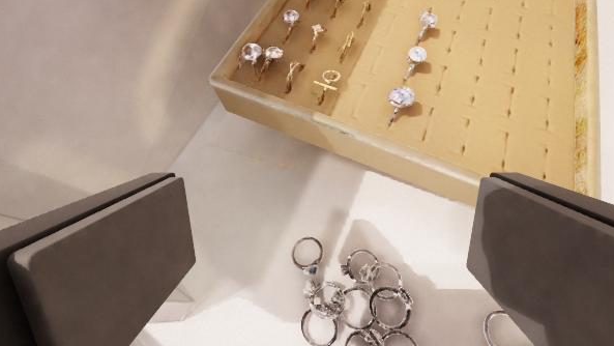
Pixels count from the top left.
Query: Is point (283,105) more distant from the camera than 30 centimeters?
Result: no
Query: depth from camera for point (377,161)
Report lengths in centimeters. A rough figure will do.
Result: 13
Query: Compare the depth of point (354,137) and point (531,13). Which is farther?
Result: point (531,13)
